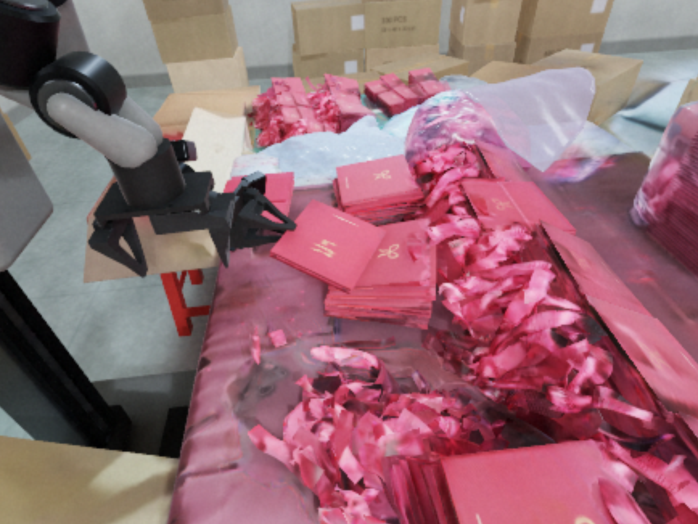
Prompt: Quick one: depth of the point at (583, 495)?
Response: ~34.9cm

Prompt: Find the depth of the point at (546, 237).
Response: ~59.1cm

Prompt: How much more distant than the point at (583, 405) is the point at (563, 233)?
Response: ~20.2cm

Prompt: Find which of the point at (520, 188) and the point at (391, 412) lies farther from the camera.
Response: The point at (520, 188)

